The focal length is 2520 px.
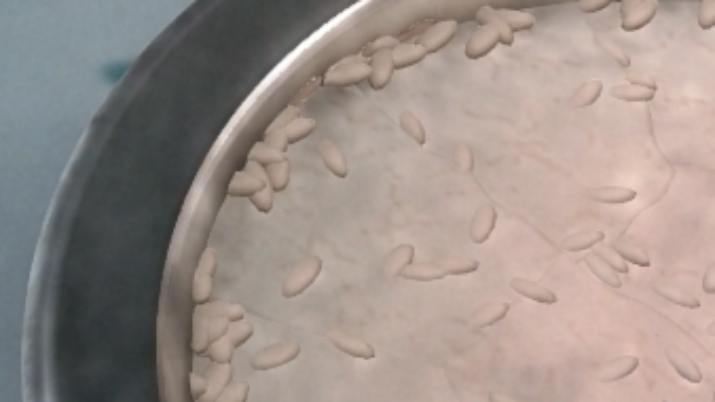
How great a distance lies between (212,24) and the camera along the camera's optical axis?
22.1 cm

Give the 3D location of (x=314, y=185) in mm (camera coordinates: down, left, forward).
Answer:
(-1, 4, 217)

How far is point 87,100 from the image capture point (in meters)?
0.271

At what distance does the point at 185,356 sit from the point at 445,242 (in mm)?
28

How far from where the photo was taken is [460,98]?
23.0 cm

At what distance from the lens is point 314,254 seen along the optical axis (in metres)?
0.212

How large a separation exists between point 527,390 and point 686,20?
0.168 feet

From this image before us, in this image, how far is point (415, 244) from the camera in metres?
0.216

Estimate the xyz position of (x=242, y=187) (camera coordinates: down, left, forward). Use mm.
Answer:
(-1, 10, 212)

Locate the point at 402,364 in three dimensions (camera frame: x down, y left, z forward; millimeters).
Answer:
(14, -4, 208)

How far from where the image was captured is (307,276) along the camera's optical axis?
8.26 inches

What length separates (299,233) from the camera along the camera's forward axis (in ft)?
0.699

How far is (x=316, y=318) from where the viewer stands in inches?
8.20

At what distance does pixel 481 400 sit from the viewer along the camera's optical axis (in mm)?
207
